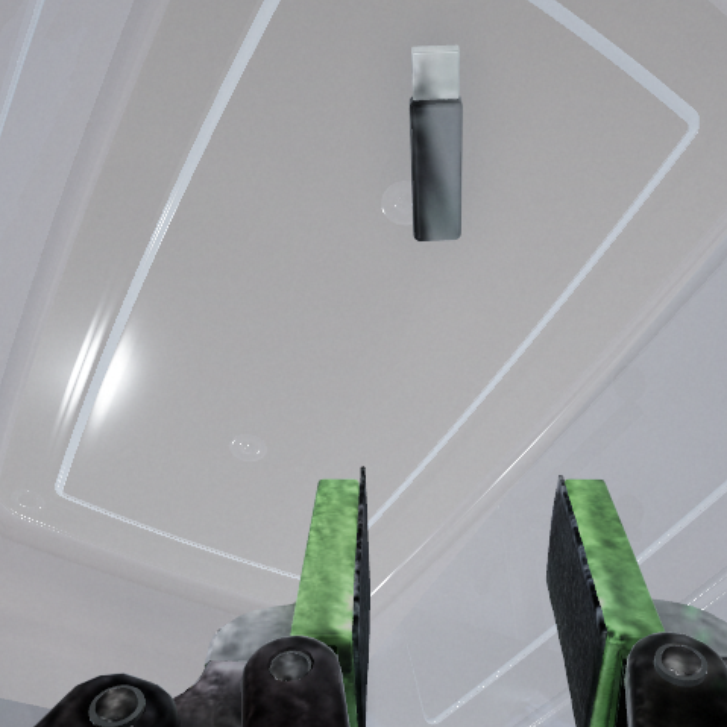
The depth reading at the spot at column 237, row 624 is 111 millimetres.
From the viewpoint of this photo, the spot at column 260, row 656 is 98 millimetres away.
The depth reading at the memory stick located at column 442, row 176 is 234 millimetres.
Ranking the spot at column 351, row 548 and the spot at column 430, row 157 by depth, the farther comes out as the spot at column 430, row 157.
